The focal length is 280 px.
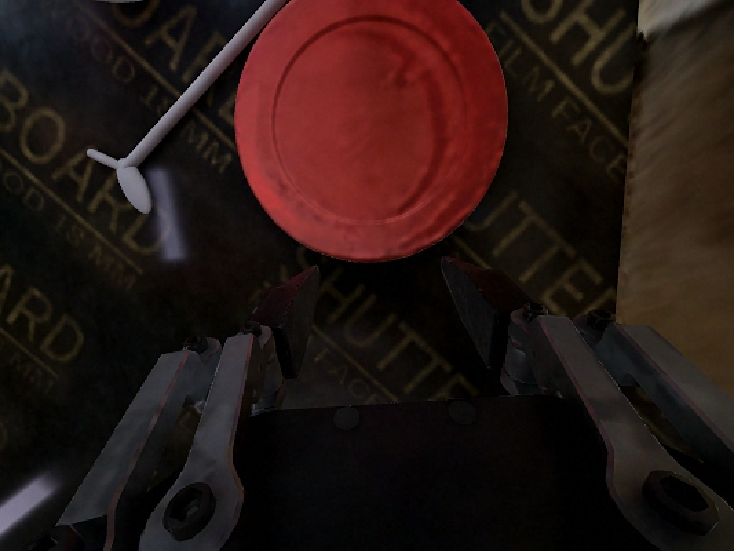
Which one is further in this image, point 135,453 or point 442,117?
point 442,117

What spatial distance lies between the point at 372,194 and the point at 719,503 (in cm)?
12.8

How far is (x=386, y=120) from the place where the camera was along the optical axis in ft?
0.433

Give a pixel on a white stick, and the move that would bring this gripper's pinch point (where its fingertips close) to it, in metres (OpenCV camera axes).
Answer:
(131, 182), offset (-0.135, -0.046, 0.011)

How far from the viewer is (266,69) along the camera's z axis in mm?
128

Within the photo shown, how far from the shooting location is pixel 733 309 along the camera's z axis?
0.377ft

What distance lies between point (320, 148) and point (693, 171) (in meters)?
0.160

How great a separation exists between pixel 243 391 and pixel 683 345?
182mm

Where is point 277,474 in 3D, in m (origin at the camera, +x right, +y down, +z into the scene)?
(-0.014, 0.030, 0.042)

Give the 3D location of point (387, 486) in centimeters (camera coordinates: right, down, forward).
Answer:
(0.3, 2.9, 3.9)

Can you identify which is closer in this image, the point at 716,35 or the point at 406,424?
the point at 406,424

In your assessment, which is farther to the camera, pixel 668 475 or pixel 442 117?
pixel 442 117

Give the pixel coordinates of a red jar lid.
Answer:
(371, 109)

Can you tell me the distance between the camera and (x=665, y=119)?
134 mm

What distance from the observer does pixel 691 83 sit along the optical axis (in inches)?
4.88

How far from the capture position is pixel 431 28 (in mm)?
125

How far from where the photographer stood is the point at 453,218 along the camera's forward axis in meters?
0.137

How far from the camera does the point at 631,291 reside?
0.155m

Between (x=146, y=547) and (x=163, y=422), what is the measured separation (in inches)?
0.80
